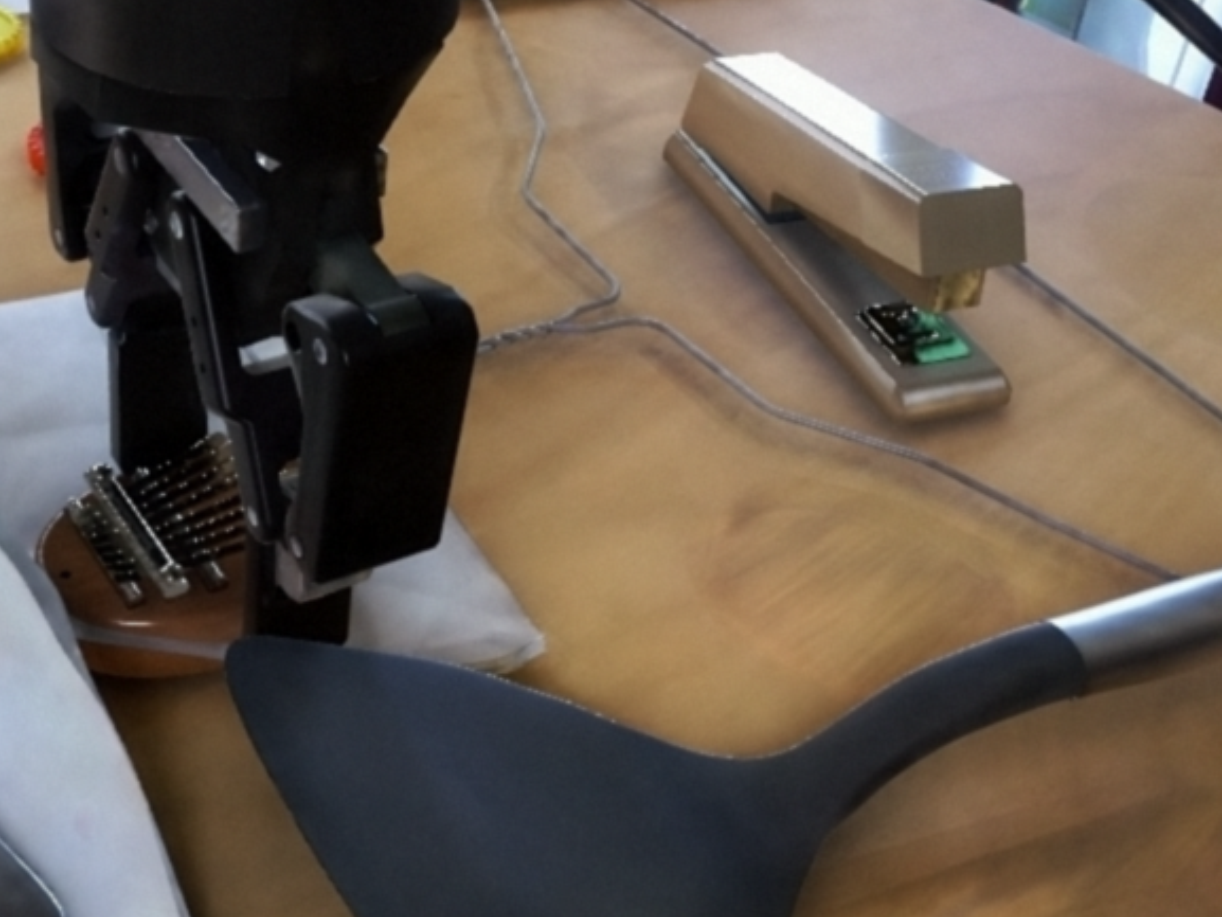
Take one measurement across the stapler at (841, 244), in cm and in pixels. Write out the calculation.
Physical size ≈ 6.6 cm
Edges: (781, 297), (952, 150)
Size in pixels = √((952 − 781)² + (297 − 150)²) = 225 px
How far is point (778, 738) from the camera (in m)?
0.437
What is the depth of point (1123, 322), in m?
0.588
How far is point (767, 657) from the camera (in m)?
0.457
